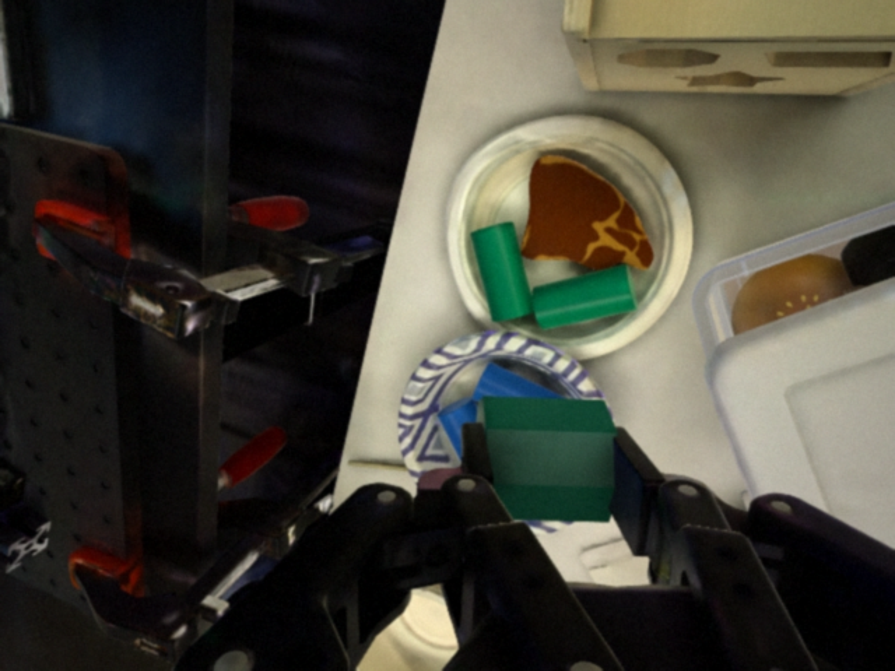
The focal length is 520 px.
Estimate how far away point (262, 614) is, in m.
0.080
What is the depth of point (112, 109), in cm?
24.2
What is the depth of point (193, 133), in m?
0.233
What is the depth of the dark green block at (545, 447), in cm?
15.9
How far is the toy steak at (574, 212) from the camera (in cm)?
31.1
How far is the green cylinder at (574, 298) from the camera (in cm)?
31.0
